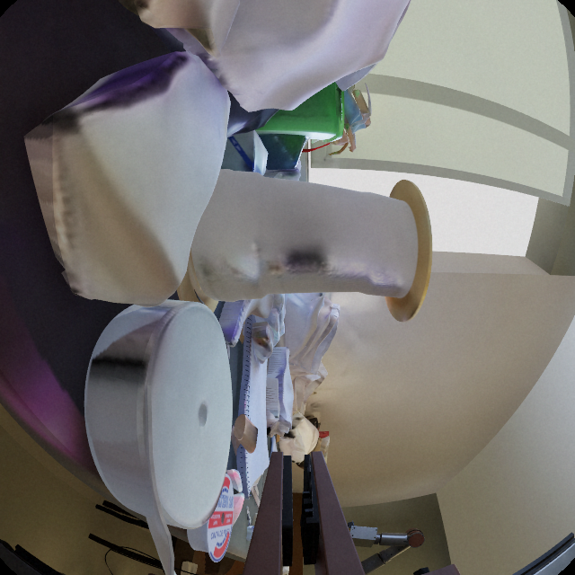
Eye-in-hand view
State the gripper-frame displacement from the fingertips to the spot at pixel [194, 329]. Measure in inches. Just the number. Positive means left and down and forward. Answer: 2.0, -2.0, 1.7
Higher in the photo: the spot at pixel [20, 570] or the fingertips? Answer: the fingertips
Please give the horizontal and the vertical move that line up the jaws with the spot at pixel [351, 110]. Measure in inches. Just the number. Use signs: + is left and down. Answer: -2.9, -10.8
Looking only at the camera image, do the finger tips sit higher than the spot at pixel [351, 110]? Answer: no
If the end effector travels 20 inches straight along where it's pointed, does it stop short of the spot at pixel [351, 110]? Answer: no
